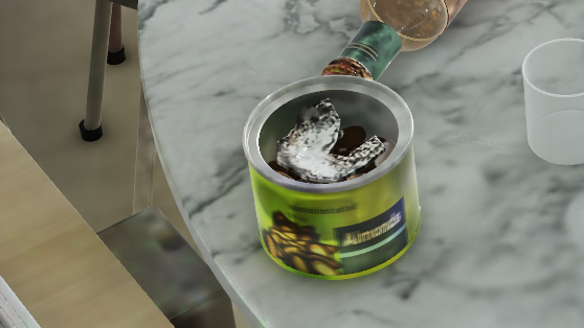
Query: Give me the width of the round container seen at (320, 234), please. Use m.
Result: ~0.08 m.
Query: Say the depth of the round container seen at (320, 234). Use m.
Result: ~1.22 m.
